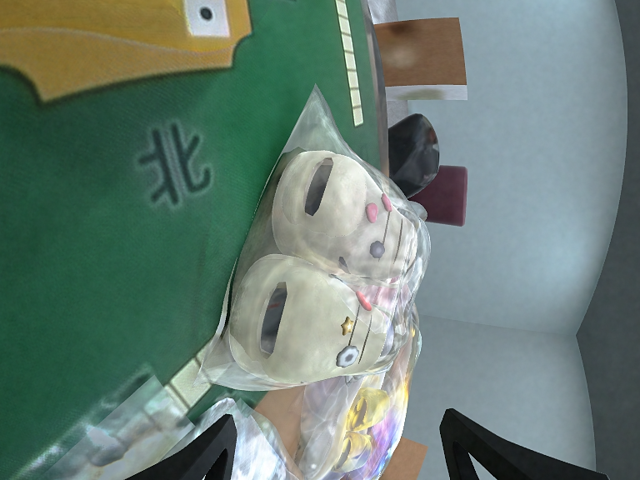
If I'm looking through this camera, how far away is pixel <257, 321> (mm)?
199
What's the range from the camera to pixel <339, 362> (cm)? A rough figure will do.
24
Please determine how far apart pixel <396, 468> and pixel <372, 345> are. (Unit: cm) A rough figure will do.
89
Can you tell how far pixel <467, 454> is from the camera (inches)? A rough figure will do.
3
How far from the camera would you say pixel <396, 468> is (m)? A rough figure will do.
0.77
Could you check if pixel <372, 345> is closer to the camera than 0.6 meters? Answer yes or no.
yes
